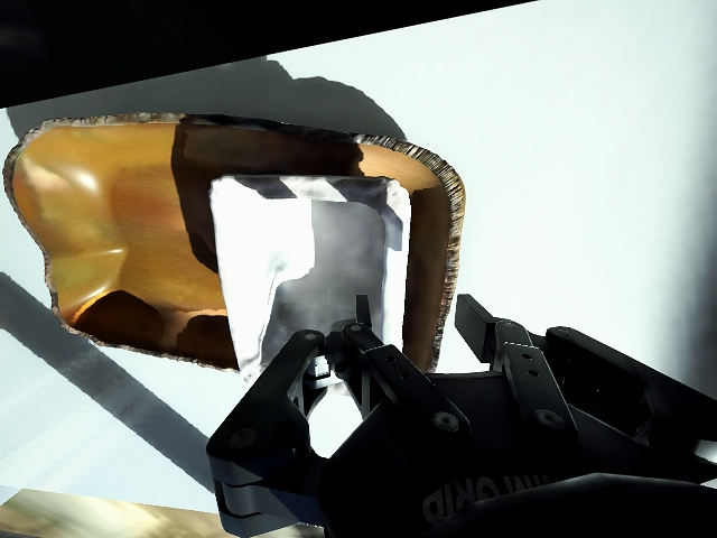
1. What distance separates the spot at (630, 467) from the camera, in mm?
~63 millimetres
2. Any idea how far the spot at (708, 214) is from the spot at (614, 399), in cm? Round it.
~28 centimetres
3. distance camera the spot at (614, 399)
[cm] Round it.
~10 centimetres
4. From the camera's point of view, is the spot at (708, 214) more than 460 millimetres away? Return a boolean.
False
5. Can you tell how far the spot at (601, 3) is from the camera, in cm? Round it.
~22 centimetres
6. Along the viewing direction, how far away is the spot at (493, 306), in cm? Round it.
~30 centimetres
